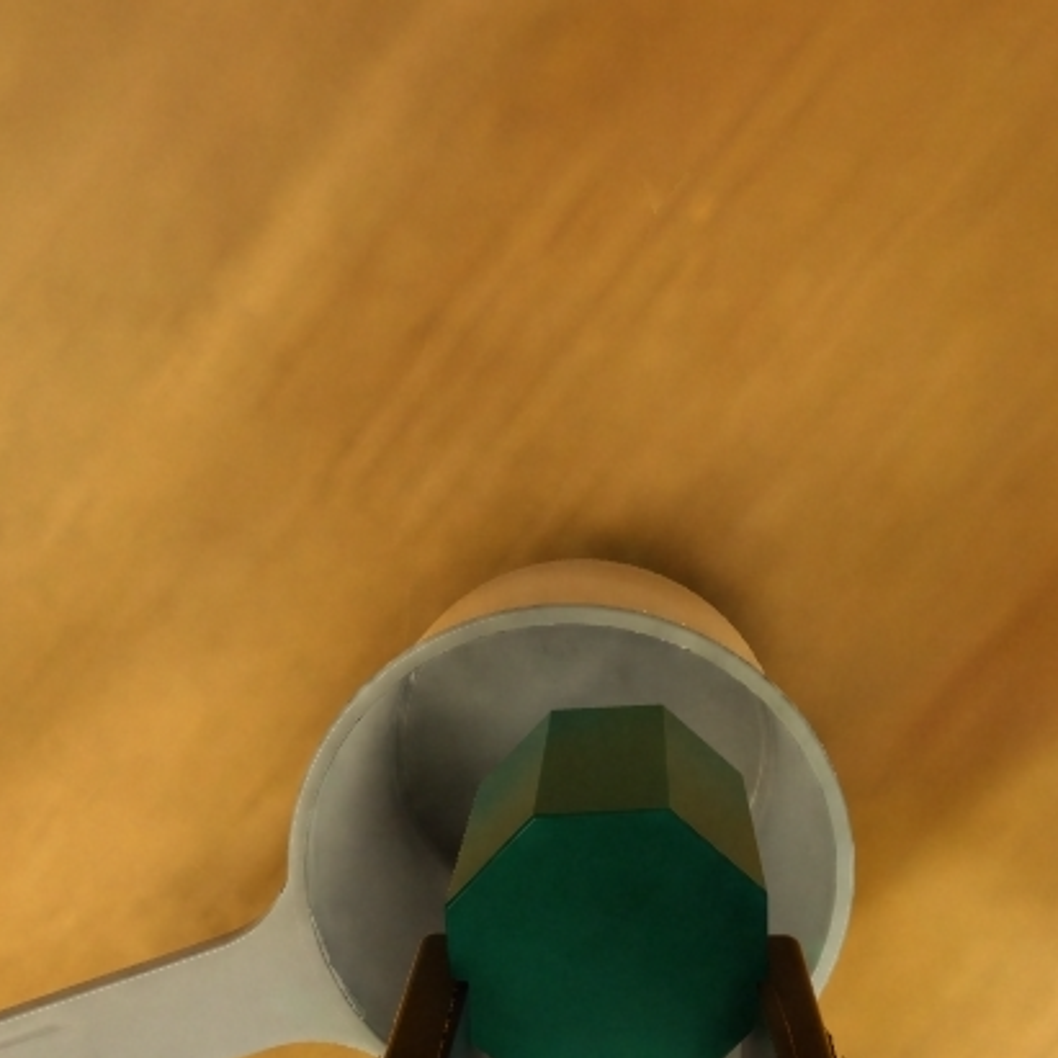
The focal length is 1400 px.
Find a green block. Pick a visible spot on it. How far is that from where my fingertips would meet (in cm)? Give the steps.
Where the fingertips would meet: pixel (611, 997), depth ≈ 18.0 cm
Green block: pixel (595, 809), depth ≈ 16.0 cm
Ahead = object depth − fingertip depth = 16.0 − 18.0 = -2.0 cm
Right of the fingertips ≈ -0.2 cm
Down from the fingertips ≈ -2.8 cm
Total distance = √(ahead² + right² + down²) = √((-2.0)² + (-0.2)² + (-2.8)²) = 3.4 cm
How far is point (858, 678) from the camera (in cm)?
27.0
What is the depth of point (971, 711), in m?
0.271
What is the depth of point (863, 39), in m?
0.245
